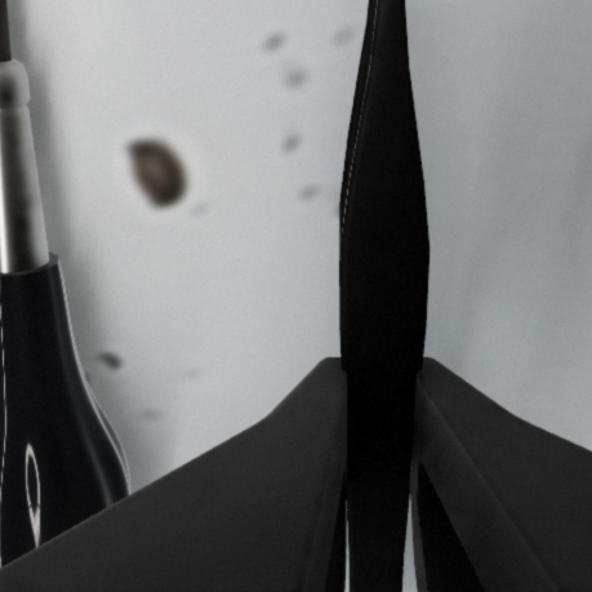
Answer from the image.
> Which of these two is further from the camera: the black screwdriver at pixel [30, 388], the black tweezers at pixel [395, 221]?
The black screwdriver
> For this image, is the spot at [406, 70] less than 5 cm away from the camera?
No
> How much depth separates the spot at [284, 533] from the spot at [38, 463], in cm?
Around 7.4 cm
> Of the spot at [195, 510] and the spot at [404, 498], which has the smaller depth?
The spot at [195, 510]
